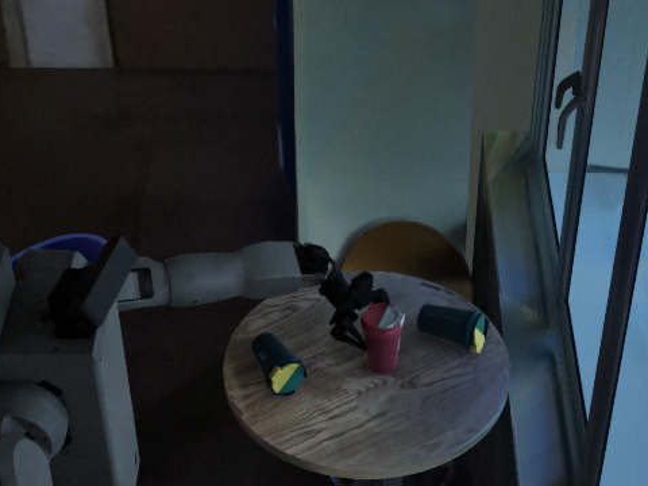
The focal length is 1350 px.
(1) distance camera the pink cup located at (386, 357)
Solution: approx. 2.77 meters
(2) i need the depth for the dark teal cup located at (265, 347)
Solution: approx. 2.78 meters
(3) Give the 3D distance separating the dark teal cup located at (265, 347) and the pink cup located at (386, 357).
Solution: approx. 0.25 meters
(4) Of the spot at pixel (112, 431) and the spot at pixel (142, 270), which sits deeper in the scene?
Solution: the spot at pixel (142, 270)
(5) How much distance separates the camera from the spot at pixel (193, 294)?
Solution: approx. 2.72 meters
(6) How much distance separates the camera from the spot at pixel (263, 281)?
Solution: approx. 2.76 meters
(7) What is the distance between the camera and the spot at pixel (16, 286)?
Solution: approx. 2.10 meters
